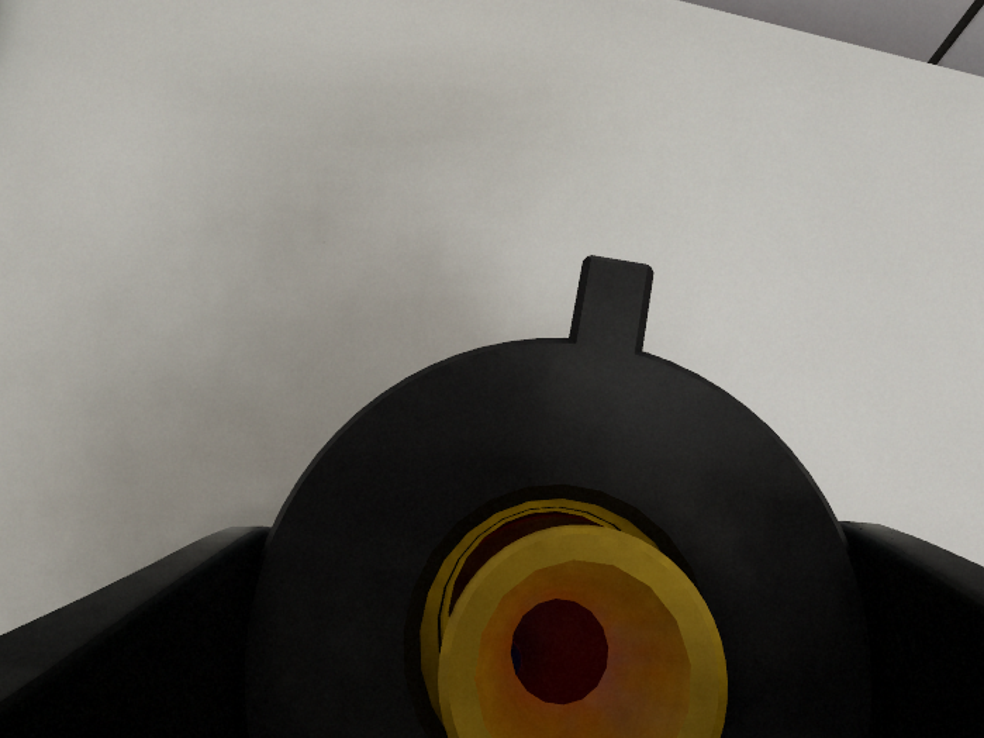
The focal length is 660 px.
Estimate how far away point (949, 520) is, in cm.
19.9
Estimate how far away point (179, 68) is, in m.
0.245
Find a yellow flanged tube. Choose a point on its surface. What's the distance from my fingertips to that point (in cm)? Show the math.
Where the fingertips would meet: pixel (553, 587), depth ≈ 8.5 cm
Yellow flanged tube: pixel (669, 717), depth ≈ 4.8 cm
Forward = object depth − fingertip depth = 4.8 − 8.5 = -3.7 cm
Right of the fingertips ≈ 0.7 cm
Down from the fingertips ≈ -0.2 cm
Total distance = √(forward² + right² + down²) = √((-3.7)² + 0.7² + (-0.2)²) = 3.8 cm
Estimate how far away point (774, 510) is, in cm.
7.3
